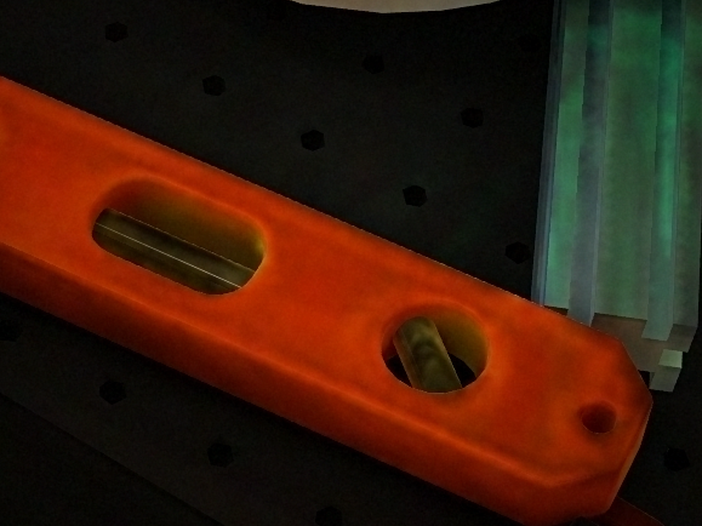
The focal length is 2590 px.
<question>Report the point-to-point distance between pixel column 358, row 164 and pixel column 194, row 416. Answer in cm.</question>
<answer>That's roughly 7.2 cm.</answer>
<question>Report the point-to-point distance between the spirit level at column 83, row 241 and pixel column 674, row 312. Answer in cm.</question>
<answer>That's roughly 11.7 cm.</answer>
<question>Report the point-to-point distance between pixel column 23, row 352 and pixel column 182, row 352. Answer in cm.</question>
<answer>That's roughly 3.5 cm.</answer>
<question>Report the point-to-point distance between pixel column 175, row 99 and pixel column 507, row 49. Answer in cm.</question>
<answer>That's roughly 7.5 cm.</answer>
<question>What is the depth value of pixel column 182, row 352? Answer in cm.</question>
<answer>Roughly 50.7 cm.</answer>
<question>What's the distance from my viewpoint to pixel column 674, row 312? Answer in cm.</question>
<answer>About 51.1 cm from the camera.</answer>
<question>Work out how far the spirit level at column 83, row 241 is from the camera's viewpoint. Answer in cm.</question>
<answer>51.0 cm.</answer>
